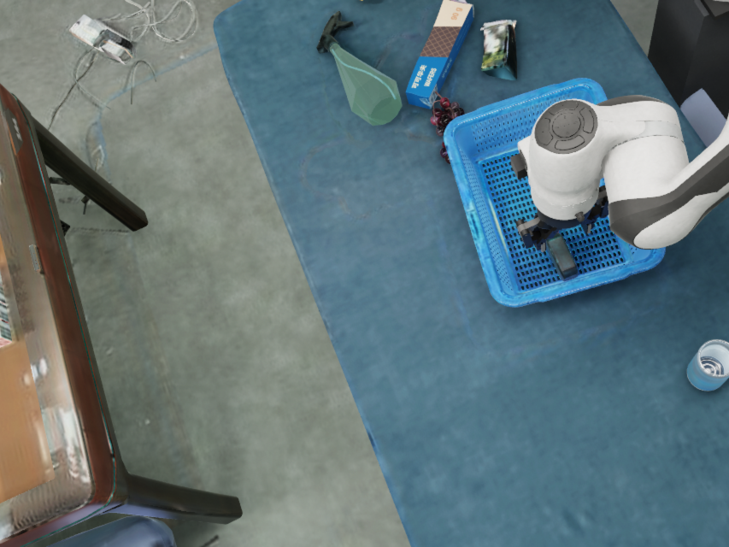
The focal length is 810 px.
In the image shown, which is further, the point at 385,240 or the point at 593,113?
the point at 385,240

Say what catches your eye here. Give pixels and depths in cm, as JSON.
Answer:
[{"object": "dark red grapes", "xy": [451, 113], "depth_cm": 144.9}, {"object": "wafer box", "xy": [443, 36], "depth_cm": 149.7}, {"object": "green spray bottle", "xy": [372, 87], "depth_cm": 144.5}, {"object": "cup", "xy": [702, 370], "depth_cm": 116.0}, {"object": "blue basket", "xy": [482, 201], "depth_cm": 139.4}]

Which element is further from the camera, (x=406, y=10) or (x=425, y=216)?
(x=406, y=10)

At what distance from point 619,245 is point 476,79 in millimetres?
410

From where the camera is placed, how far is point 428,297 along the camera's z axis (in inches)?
54.43

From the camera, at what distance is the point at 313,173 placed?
150.9cm

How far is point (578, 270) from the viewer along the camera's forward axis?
1339 millimetres

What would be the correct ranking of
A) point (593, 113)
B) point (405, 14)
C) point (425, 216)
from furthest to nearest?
point (405, 14)
point (425, 216)
point (593, 113)

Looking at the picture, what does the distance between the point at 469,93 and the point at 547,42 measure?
16.9cm

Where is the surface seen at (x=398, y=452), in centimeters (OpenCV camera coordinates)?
(5.5, 28.8, 130.8)

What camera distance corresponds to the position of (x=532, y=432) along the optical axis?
1.27 meters

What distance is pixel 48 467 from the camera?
1423 mm

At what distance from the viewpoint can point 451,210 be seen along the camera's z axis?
1.43 metres

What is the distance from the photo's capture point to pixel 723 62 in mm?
1626

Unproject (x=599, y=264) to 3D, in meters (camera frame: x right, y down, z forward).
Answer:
(0.383, -0.015, 1.337)

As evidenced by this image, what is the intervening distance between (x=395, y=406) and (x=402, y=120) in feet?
1.74

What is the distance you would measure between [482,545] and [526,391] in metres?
0.24

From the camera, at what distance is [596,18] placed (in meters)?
1.49
